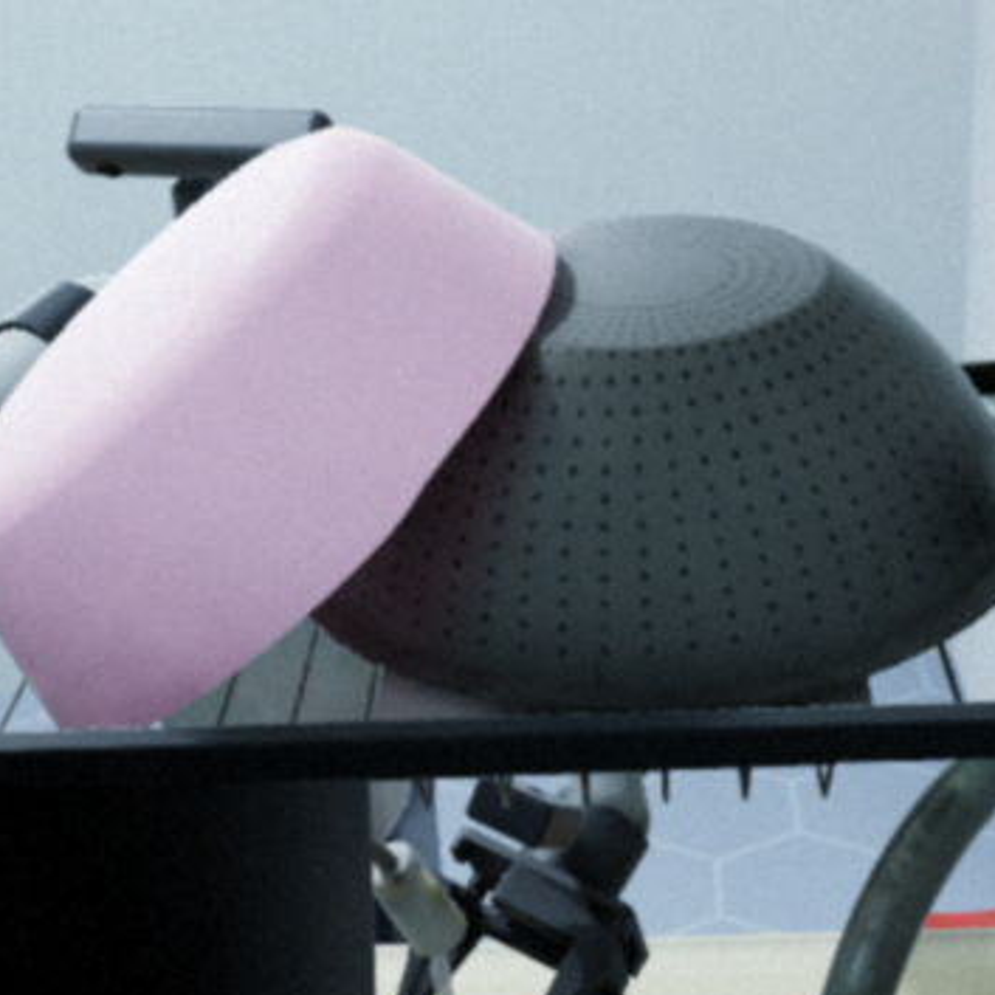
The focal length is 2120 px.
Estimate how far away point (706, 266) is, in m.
0.692
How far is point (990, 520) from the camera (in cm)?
67.7
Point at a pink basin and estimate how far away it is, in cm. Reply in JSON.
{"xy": [373, 300], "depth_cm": 62.1}
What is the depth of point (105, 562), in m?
0.617
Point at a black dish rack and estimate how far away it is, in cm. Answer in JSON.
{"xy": [449, 751], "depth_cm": 59.6}
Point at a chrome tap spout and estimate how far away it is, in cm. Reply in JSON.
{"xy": [914, 878], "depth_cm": 75.9}
